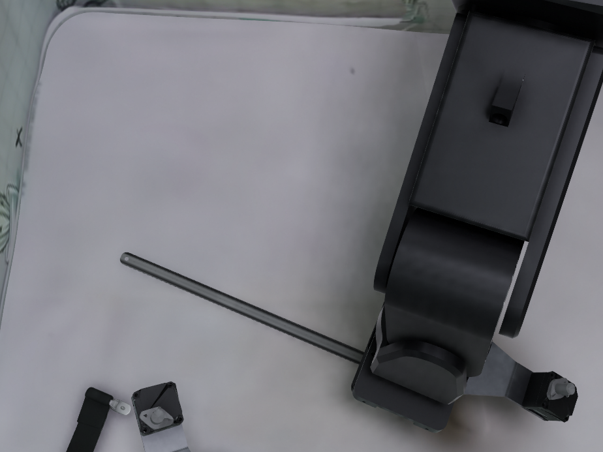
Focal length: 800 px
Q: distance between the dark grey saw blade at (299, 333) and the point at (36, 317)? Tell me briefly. The distance is about 216mm.
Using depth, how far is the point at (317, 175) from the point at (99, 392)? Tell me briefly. The distance is about 261mm.
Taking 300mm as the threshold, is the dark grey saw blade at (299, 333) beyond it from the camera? yes
